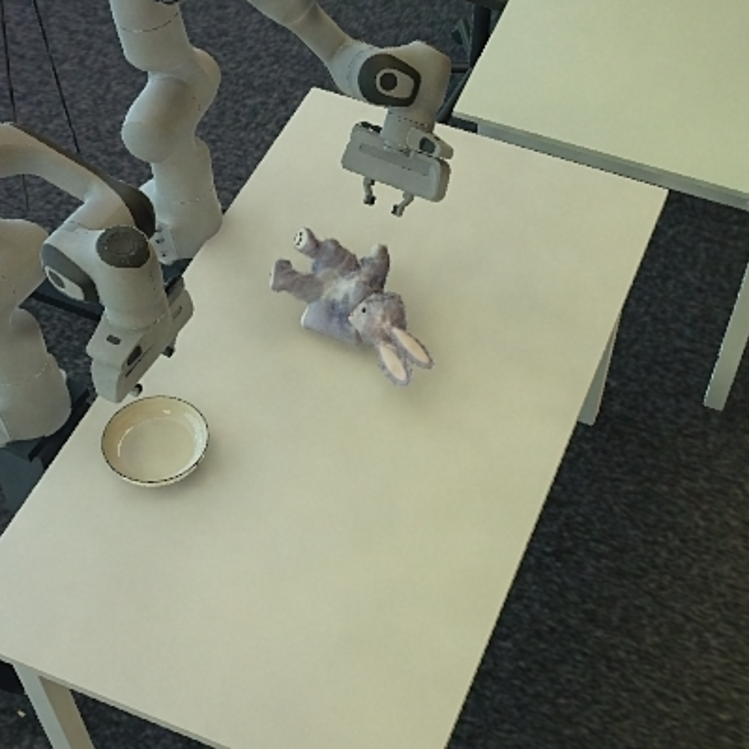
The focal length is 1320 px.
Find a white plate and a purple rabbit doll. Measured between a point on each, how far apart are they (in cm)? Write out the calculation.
White plate: at (167, 433), depth ≈ 227.5 cm
Purple rabbit doll: at (339, 293), depth ≈ 238.0 cm
Gap in the image plane ≈ 38.4 cm
Depth gap = 238.0 - 227.5 = 10.5 cm
Straight-line distance = √(gap in the image plane² + depth gap²) = √(38.4² + 10.5²) = 39.8 cm
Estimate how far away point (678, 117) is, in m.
2.853
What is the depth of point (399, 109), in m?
2.281
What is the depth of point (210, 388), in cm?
234.6
